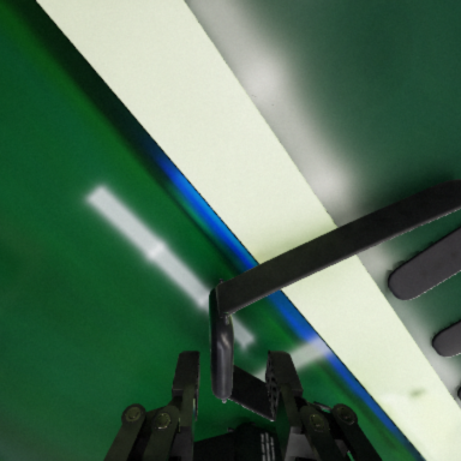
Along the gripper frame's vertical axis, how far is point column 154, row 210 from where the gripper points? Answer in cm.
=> Up 6 centimeters.
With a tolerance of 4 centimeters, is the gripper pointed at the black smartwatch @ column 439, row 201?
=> No.
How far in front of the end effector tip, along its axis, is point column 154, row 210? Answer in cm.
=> 3 centimeters.
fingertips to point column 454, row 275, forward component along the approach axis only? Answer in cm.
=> 3 centimeters.
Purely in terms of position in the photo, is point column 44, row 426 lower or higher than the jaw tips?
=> Lower.
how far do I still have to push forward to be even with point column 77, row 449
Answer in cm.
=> 3 centimeters.
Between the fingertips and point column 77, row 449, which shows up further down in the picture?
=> Point column 77, row 449.
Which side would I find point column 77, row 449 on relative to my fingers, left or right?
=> Left.
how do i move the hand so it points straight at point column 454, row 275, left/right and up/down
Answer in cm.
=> Right 12 centimeters, up 2 centimeters.
